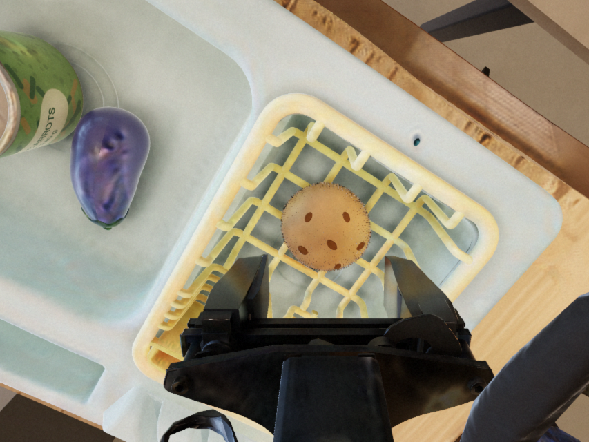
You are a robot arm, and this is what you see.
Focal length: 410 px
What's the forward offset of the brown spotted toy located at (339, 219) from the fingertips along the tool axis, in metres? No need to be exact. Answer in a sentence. Looking down the gripper's axis, the fingertips are behind the brown spotted toy located at (339, 219) by 0.05 m.
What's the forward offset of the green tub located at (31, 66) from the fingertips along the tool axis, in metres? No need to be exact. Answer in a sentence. Looking down the gripper's axis, the fingertips are behind the green tub located at (31, 66) by 0.05 m.
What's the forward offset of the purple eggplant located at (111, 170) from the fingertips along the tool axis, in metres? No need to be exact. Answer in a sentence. Looking down the gripper's axis, the fingertips are behind the purple eggplant located at (111, 170) by 0.05 m.
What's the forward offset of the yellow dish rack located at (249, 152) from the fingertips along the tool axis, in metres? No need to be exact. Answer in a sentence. Looking down the gripper's axis, the fingertips are behind the yellow dish rack located at (249, 152) by 0.02 m.
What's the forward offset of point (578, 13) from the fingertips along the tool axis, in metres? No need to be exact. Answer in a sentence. Looking down the gripper's axis, the fingertips are behind point (578, 13) by 0.13 m.
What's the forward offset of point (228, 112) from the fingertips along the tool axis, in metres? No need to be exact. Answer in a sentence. Looking down the gripper's axis, the fingertips are behind point (228, 112) by 0.09 m.
